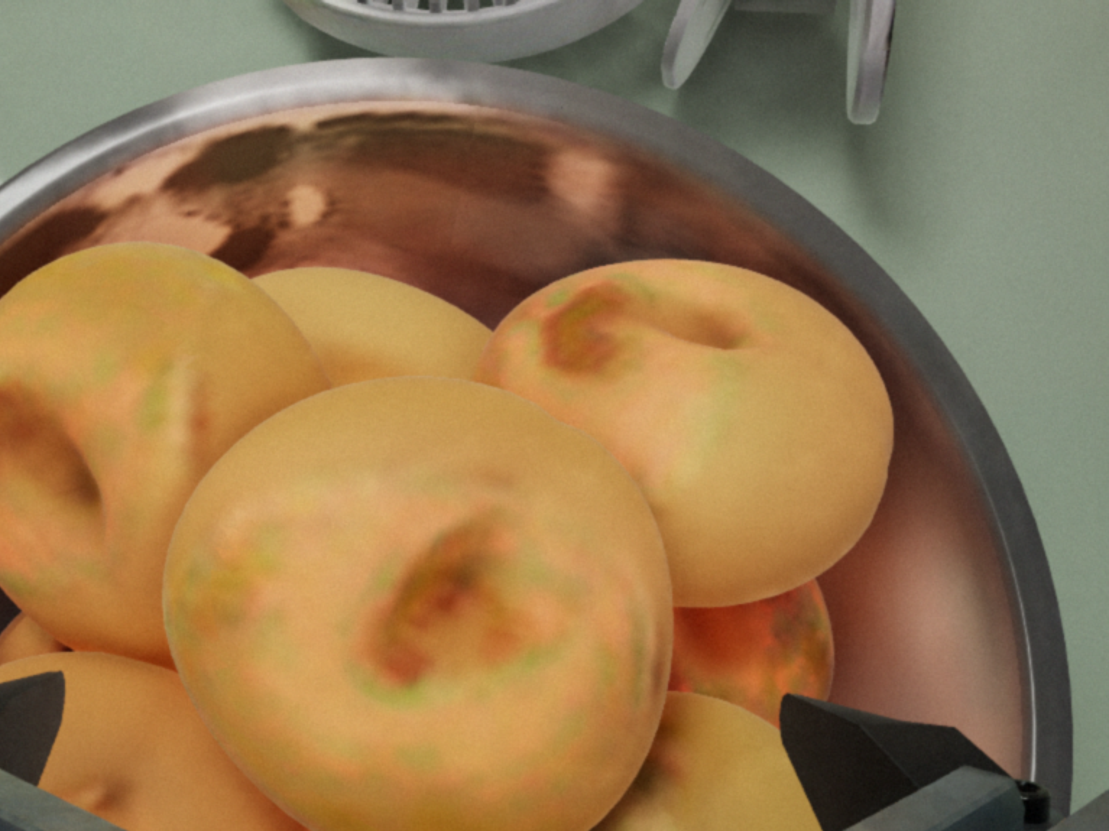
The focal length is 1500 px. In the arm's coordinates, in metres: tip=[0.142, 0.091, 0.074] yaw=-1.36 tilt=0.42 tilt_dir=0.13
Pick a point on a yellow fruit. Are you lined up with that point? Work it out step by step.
Yellow fruit: at (370, 609)
Spot straight below the gripper: (416, 684)
Offset right in the image ≈ -0.007 m
Offset up in the image ≈ 0.013 m
Image right, in the arm's axes = (cos(yaw), sin(yaw)) = (cos(-1.36), sin(-1.36)) = (0.209, -0.978)
Image up, in the arm's axes = (-sin(yaw), cos(yaw)) = (0.978, 0.209)
Move = offset right × image right + offset up × image up = -0.007 × (0.209, -0.978) + 0.013 × (0.978, 0.209) = (0.011, 0.010) m
New position = tip + move = (0.142, 0.091) + (0.011, 0.010) = (0.153, 0.101) m
Distance to move = √(0.011² + 0.010²) = 0.015 m
Lined up (within 0.02 m)? 0.015 < 0.02, so yes
